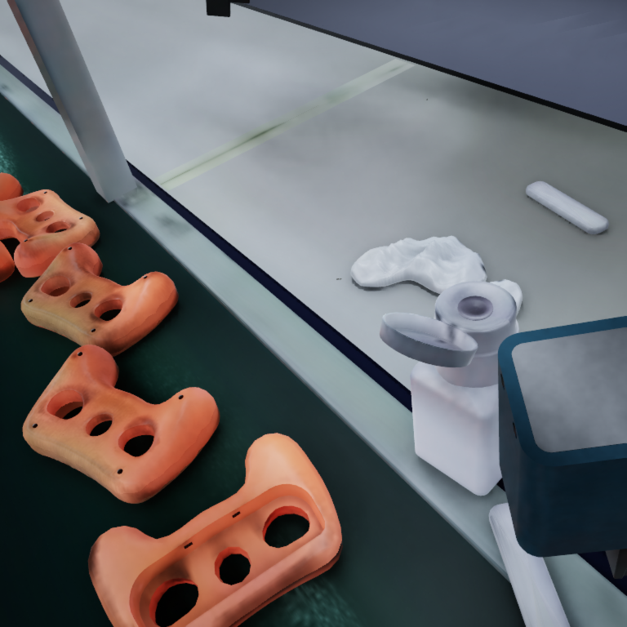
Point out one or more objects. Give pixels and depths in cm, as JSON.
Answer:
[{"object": "white stick", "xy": [540, 191], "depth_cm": 59.1}]

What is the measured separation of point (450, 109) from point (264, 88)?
26.8 centimetres

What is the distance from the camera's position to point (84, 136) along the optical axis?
0.681 m

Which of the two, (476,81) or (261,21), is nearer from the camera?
(476,81)

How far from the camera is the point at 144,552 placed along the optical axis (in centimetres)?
37.0

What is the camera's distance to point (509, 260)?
54.3cm

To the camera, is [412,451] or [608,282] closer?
[412,451]

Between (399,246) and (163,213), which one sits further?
(163,213)

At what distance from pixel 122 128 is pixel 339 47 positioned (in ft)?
1.073

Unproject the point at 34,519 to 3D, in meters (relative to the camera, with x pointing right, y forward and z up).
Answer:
(-0.188, 0.442, -0.139)

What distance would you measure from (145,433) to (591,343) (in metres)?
0.334

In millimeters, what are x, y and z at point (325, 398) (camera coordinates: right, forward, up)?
(8, 469, -61)

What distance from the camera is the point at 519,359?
0.677ft

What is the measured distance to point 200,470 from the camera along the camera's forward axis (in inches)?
17.61

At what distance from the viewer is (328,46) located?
0.947 meters

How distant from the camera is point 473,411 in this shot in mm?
343

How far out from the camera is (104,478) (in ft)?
1.404

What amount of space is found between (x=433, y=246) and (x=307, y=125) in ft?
1.052
